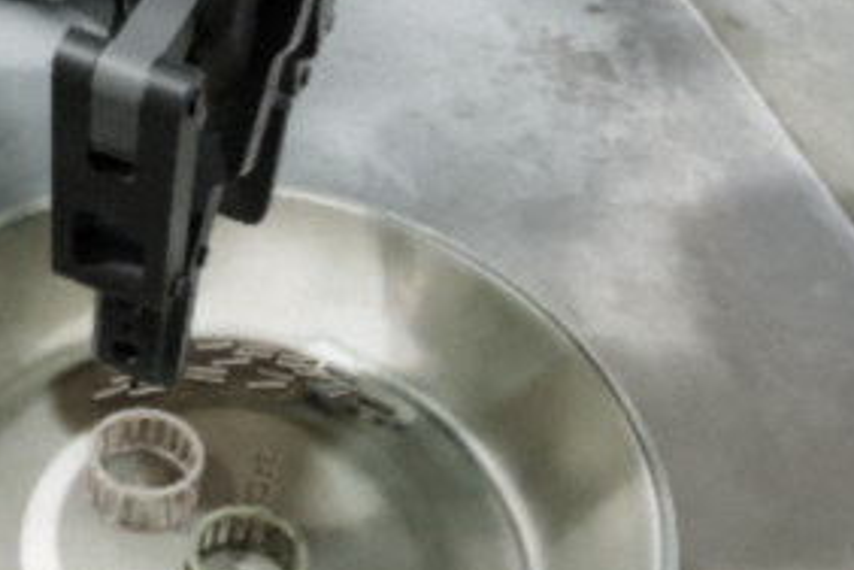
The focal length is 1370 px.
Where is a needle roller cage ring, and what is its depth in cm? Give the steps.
Position in the image: (101, 474)
Opposite edges: (143, 409), (143, 533)
Size in pixels = 533 − 409 = 124 px
Actual size ≈ 3.7 cm
Depth = focal length × actual size ÷ size in pixels = 1370 × 3.7 ÷ 124 = 40.9 cm
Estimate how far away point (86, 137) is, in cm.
24.8
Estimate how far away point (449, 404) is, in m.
0.455
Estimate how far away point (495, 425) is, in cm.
44.5
